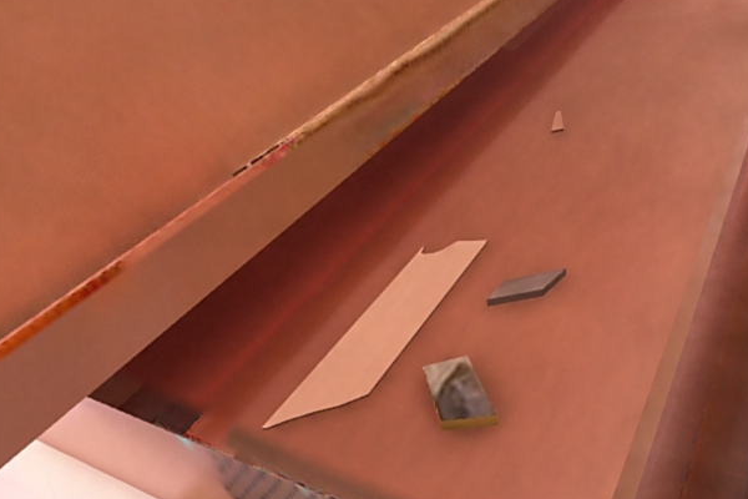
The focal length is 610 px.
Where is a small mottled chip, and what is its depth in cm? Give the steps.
Position in the image: (471, 403)
Endpoints: (434, 404), (483, 388)
Size in pixels = √((483 - 434)² + (404 - 388)²) = 52 px
True size ≈ 1.4 cm
Distance = focal length × true size / size in pixels = 610 × 1.4 / 52 = 16.4 cm
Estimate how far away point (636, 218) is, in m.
0.224
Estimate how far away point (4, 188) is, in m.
0.158
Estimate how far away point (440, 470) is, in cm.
15.2
